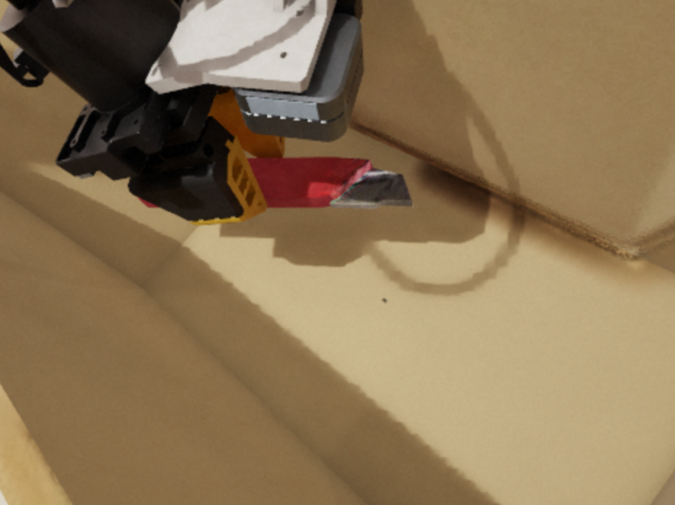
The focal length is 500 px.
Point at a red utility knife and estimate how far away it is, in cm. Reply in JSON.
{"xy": [312, 174], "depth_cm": 27.5}
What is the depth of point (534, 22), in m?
0.187
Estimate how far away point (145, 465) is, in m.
0.134
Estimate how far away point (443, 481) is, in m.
0.260
